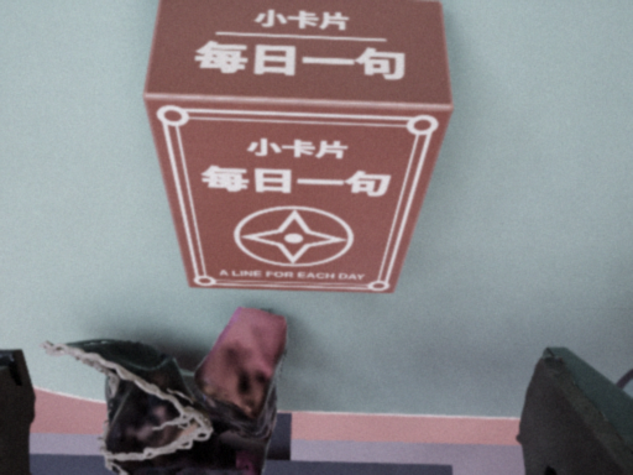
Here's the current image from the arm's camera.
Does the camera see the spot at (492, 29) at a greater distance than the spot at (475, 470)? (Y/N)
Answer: N
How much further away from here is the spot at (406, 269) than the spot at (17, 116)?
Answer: Approx. 48mm
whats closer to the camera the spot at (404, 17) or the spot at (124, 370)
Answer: The spot at (404, 17)
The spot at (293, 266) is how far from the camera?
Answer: Approx. 130mm
